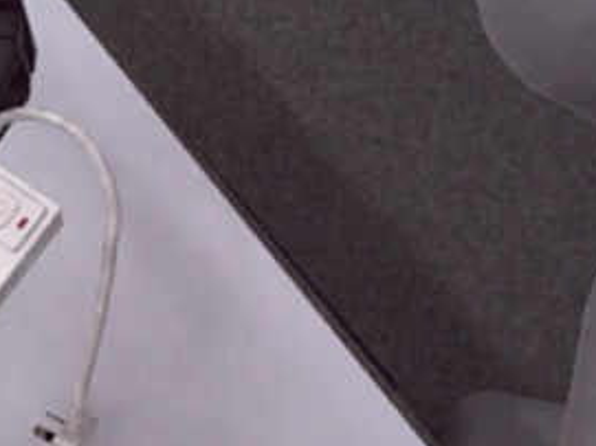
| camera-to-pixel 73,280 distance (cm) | 103.0 |
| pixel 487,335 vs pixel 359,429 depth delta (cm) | 62.7 |
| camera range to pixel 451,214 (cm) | 164.2 |
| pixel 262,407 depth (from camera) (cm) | 98.1 |
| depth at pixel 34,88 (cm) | 108.3 |
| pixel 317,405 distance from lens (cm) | 97.6 |
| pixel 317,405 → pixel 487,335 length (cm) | 64.2 |
